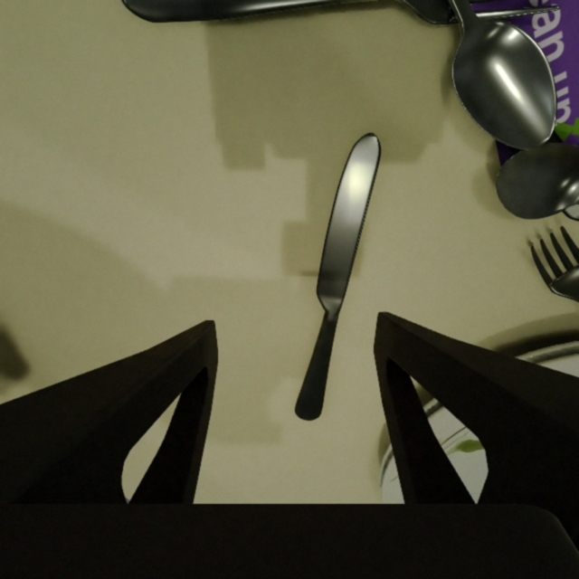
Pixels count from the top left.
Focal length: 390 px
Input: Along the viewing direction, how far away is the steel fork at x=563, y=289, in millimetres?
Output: Maybe 242 mm.
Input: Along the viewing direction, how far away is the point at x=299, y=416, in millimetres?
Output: Maybe 305 mm.
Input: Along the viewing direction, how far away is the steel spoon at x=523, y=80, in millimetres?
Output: Maybe 174 mm.
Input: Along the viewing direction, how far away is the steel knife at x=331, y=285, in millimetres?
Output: Maybe 240 mm.
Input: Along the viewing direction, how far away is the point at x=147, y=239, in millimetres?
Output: Maybe 226 mm.
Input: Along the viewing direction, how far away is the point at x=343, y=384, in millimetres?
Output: Maybe 292 mm.
